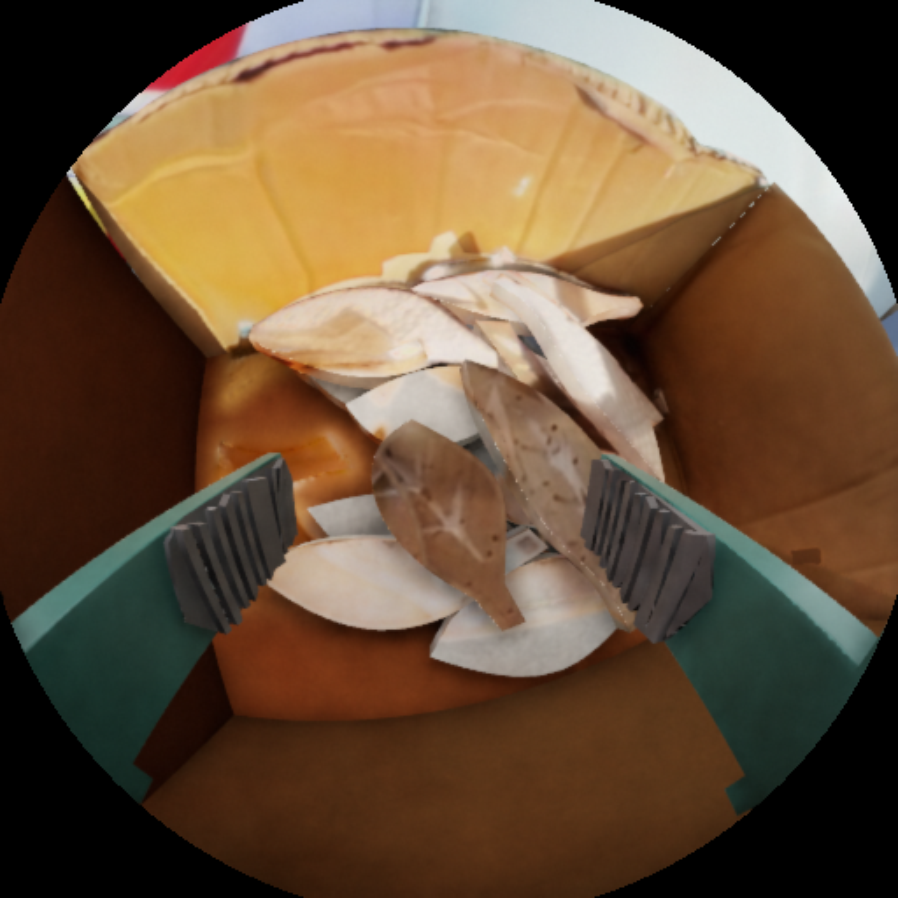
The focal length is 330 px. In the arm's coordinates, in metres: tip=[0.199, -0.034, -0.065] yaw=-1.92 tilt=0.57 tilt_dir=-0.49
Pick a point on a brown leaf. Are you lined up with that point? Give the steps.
Brown leaf: pixel (441, 516)
Where the gripper would land: (434, 510)
Gap right in the image ≈ 0.003 m
Gap up in the image ≈ -0.002 m
Image right, in the arm's axes = (cos(yaw), sin(yaw)) = (cos(-1.92), sin(-1.92)) = (-0.342, -0.940)
Image up, in the arm's axes = (-sin(yaw), cos(yaw)) = (0.940, -0.342)
Move = gap right · image right + gap up · image up = 0.003 · (-0.342, -0.940) + (-0.002) · (0.940, -0.342) = (-0.003, -0.002) m
Target = tip + move = (0.199, -0.034) + (-0.003, -0.002) = (0.196, -0.036) m
Distance to move = √((-0.003)² + (-0.002)²) = 0.004 m
Lined up (within 0.02 m)? 0.004 < 0.02, so yes
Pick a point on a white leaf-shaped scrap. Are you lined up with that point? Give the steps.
White leaf-shaped scrap: pixel (569, 341)
Where the gripper would land: (434, 510)
Gap right in the image ≈ 0.055 m
Gap up in the image ≈ 0.068 m
Image right, in the arm's axes = (cos(yaw), sin(yaw)) = (cos(-1.92), sin(-1.92)) = (-0.342, -0.940)
Image up, in the arm's axes = (-sin(yaw), cos(yaw)) = (0.940, -0.342)
Move = gap right · image right + gap up · image up = 0.055 · (-0.342, -0.940) + 0.068 · (0.940, -0.342) = (0.045, -0.075) m
Target = tip + move = (0.199, -0.034) + (0.045, -0.075) = (0.244, -0.109) m
Distance to move = √(0.045² + (-0.075)²) = 0.087 m
Lined up (within 0.02 m)? 0.087 ≥ 0.02, so no
